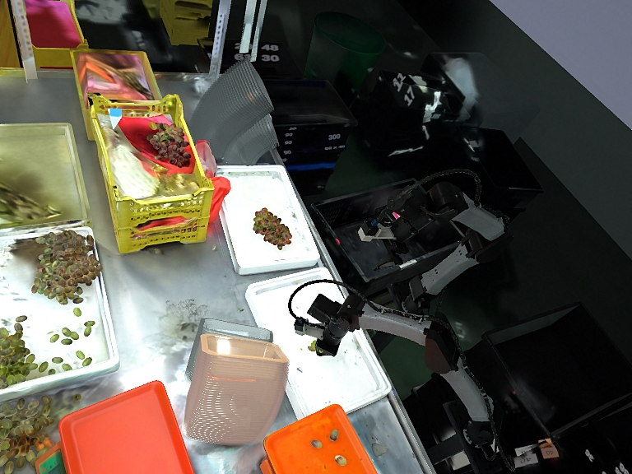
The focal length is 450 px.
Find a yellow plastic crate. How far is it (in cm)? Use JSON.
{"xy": [203, 206], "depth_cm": 140.9}
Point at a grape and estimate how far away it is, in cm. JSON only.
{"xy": [17, 453], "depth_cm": 100.6}
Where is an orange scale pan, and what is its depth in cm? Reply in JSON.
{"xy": [284, 454], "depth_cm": 109.1}
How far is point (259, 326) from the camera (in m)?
1.389
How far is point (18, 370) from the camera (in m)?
1.097
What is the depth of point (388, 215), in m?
2.067
